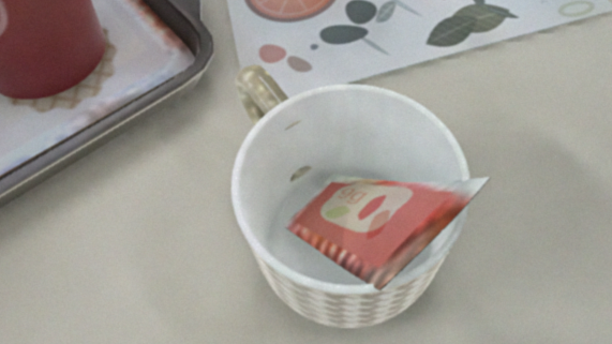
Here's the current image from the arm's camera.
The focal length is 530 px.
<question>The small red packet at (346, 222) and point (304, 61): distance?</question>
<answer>11.6 cm.</answer>
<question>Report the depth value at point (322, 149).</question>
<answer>22.5 cm.</answer>
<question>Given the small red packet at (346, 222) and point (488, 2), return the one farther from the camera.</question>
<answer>Point (488, 2).</answer>
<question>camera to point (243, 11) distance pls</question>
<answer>30.3 cm.</answer>
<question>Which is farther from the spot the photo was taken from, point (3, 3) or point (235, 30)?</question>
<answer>Point (235, 30).</answer>
